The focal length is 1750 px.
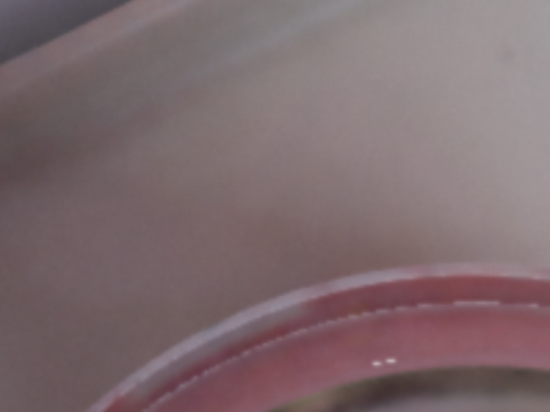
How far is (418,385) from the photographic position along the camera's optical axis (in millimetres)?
116

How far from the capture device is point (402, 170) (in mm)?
235

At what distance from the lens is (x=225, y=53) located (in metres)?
0.237

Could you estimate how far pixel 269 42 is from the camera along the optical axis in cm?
23.7

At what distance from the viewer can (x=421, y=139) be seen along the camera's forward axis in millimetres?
236

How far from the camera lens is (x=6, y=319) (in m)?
0.237

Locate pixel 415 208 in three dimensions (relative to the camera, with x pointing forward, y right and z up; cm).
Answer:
(23.5, 1.9, 0.0)

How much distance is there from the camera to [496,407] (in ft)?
0.379

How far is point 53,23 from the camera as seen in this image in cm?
24.4

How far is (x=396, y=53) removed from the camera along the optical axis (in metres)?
0.237
